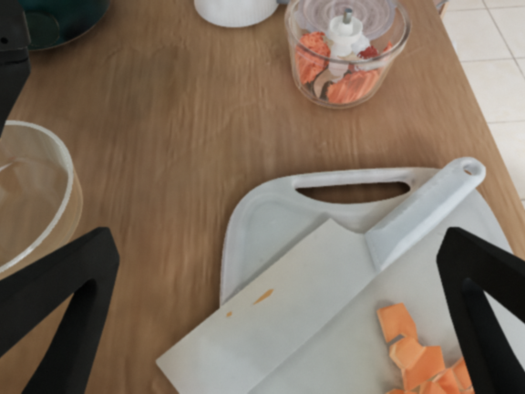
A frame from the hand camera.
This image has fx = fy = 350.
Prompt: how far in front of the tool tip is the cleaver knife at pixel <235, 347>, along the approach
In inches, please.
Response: Looks like 1.7 inches.

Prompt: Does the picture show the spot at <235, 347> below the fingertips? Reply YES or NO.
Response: YES.

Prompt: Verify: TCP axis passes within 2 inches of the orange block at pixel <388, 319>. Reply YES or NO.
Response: NO

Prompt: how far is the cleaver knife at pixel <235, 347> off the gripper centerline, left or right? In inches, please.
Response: 0.9 inches left, more or less.

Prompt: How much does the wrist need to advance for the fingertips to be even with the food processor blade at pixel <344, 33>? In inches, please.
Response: About 9.4 inches.

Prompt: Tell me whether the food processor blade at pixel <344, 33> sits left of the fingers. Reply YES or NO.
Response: NO

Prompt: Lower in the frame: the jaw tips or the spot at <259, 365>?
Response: The spot at <259, 365> is lower in the frame.

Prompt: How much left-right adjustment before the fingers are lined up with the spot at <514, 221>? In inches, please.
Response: For the spot at <514, 221>: 7.4 inches right.

